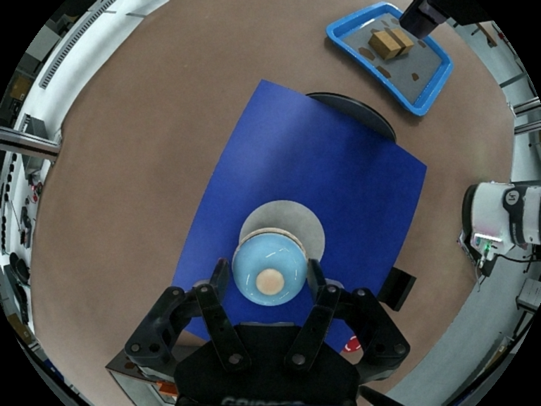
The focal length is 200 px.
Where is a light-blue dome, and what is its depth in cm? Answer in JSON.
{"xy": [270, 276], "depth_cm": 12.6}
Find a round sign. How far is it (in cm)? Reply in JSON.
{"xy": [366, 119], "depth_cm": 17.7}
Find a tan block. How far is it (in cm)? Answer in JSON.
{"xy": [395, 44], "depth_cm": 26.2}
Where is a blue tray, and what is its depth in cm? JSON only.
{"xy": [338, 31], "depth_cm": 29.2}
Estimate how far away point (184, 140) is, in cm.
31.3
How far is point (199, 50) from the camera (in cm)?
31.1
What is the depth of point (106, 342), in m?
0.318
